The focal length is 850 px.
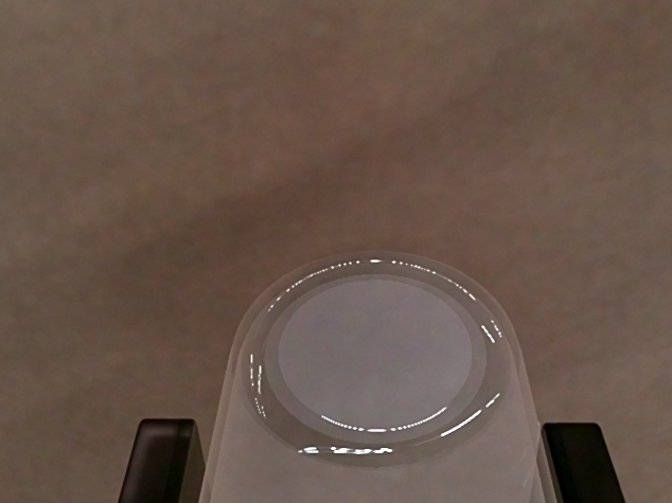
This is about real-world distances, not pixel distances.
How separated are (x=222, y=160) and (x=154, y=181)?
1.6cm

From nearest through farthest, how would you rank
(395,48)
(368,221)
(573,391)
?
(395,48)
(368,221)
(573,391)

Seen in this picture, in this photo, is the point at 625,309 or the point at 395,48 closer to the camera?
the point at 395,48

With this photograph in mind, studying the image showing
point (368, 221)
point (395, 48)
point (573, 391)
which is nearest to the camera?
point (395, 48)

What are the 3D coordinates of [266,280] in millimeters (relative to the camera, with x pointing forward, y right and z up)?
(199, -16, -7)

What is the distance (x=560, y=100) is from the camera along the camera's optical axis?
174mm

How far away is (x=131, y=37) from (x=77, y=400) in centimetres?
9.9

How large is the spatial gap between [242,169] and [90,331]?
0.059 metres

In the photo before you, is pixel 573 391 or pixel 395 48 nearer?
pixel 395 48

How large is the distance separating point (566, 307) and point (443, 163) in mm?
50

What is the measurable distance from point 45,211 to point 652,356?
0.149 metres

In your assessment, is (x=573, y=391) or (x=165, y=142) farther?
(x=573, y=391)

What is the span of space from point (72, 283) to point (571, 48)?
0.401 feet

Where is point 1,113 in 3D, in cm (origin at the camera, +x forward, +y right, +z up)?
(17.6, -6.9, 2.8)

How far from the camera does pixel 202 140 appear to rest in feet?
0.588

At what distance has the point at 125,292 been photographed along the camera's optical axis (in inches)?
7.90

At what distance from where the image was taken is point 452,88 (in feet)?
0.567

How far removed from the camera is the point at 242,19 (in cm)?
16.5

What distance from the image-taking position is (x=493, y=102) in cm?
17.5

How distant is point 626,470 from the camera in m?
0.233

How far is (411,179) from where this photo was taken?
184 mm

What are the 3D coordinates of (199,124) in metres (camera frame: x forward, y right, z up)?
(0.177, -0.028, 0.026)

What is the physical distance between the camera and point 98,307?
20.3 cm
